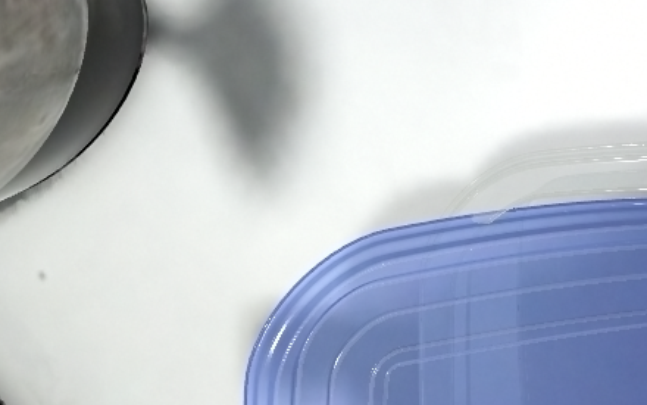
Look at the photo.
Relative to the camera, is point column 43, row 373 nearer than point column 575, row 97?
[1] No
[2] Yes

[1]

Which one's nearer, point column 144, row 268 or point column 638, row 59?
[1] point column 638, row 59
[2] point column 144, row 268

[1]

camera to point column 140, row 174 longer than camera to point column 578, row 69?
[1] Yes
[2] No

[1]

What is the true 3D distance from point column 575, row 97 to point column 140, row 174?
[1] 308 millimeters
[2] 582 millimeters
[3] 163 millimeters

[3]

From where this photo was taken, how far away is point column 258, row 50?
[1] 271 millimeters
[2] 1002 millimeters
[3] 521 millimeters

[1]

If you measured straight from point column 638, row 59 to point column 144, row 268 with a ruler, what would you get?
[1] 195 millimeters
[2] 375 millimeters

[1]

